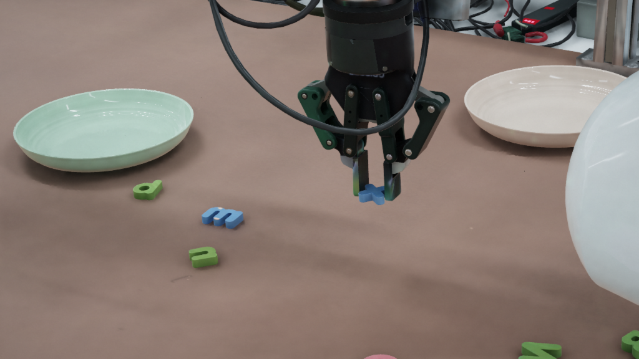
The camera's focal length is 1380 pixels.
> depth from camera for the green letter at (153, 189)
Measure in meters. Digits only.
1.42
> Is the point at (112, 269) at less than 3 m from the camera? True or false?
true
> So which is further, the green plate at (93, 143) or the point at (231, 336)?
green plate at (93, 143)
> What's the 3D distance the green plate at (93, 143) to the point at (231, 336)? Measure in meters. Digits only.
0.45
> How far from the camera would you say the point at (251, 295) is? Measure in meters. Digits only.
1.23
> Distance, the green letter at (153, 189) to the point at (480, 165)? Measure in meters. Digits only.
0.34
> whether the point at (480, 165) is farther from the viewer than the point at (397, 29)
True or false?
true
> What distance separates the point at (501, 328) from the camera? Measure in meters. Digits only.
1.15
